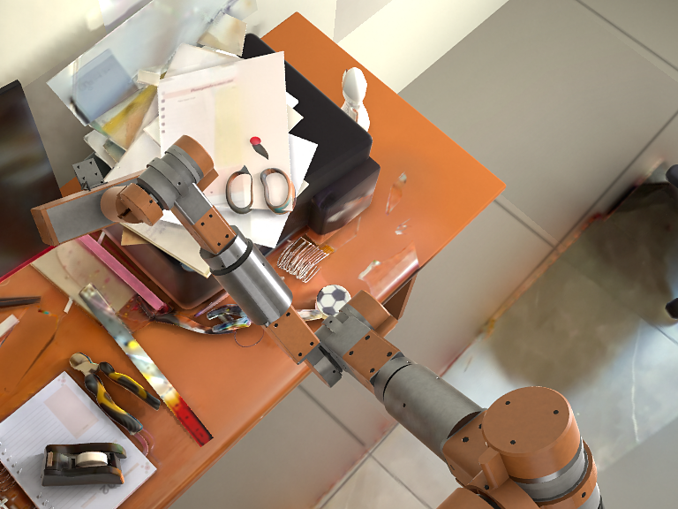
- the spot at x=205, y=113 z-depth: 1.3 m
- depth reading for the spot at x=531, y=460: 0.7 m
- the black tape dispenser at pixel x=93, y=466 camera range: 1.3 m
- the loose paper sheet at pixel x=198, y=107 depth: 1.3 m
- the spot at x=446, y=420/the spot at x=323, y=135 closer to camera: The spot at x=446, y=420
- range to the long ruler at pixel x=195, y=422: 1.4 m
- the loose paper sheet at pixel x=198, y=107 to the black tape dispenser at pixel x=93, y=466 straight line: 0.5 m
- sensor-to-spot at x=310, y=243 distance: 1.5 m
